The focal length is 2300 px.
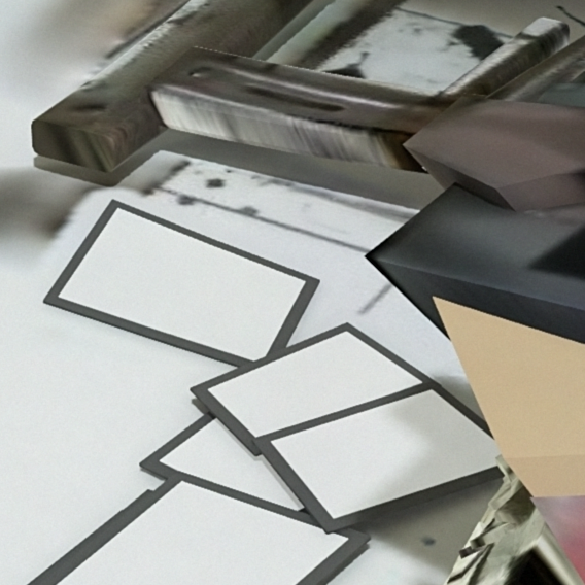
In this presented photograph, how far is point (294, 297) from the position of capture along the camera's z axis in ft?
4.235

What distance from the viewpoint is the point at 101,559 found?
3.552ft

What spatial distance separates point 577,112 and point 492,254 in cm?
10.4

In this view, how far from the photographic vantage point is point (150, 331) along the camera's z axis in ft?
4.137

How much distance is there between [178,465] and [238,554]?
0.270 ft

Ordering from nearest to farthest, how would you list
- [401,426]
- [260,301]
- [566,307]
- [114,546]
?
[566,307] → [114,546] → [401,426] → [260,301]

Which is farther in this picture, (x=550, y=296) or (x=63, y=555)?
(x=63, y=555)

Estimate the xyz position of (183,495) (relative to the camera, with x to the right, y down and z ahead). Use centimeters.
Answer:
(-5.3, 10.0, 112.5)

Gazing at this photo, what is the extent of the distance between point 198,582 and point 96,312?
250 mm

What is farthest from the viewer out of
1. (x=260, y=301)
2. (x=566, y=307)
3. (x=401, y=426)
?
(x=260, y=301)

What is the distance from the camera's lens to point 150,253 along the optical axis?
4.362 feet

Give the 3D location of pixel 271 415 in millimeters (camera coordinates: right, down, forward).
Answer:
(-11, 63, 1182)

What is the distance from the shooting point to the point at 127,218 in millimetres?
1363

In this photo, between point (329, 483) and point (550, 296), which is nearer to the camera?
point (550, 296)

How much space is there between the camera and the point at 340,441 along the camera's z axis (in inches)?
45.74

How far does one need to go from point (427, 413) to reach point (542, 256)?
11.43 inches

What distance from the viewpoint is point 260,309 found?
1280 millimetres

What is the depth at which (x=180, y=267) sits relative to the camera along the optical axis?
131.7cm

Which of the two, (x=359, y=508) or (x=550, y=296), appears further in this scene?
(x=359, y=508)

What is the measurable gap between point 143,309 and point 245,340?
0.213 feet

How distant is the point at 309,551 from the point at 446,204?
20.9 cm

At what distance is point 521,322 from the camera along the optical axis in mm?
897

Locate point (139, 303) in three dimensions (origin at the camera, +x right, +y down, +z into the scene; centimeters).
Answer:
(-8.5, 0.6, 128.4)
